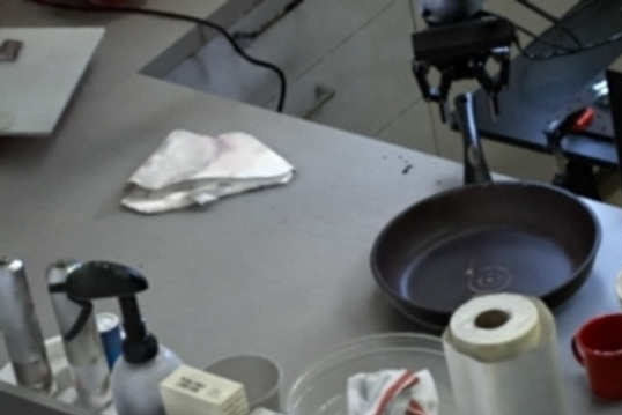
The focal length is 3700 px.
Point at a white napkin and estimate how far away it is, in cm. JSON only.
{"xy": [180, 156], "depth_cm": 528.8}
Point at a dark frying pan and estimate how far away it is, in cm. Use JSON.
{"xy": [460, 252], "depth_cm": 505.1}
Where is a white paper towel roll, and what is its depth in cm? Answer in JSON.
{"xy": [501, 360], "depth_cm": 439.5}
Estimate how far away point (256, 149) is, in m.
5.299
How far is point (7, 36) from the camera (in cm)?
557.0
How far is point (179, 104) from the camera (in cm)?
545.6
